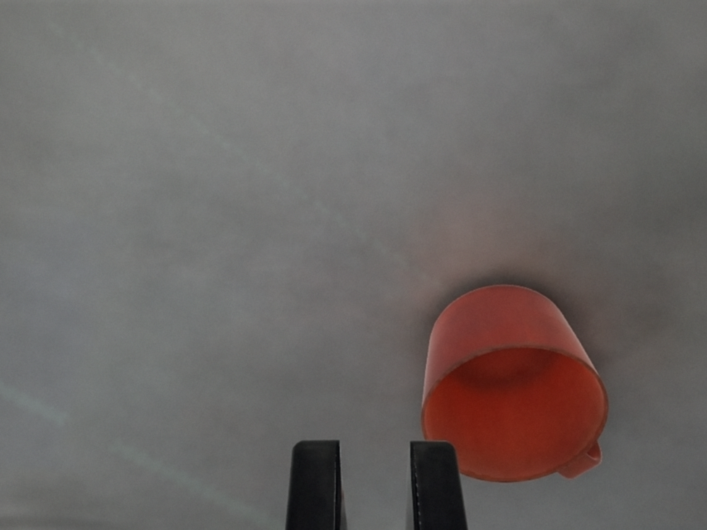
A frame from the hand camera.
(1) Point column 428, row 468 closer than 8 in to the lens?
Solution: yes
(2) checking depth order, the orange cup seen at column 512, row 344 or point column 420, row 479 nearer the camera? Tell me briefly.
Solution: The nearer one is point column 420, row 479.
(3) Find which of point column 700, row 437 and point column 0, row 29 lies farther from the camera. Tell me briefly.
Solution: Point column 700, row 437 is further.
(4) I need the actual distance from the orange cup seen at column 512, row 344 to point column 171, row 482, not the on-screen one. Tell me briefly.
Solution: My estimate is 6.3 in.
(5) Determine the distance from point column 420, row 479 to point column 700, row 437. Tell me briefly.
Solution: Somewhere around 10.4 in.
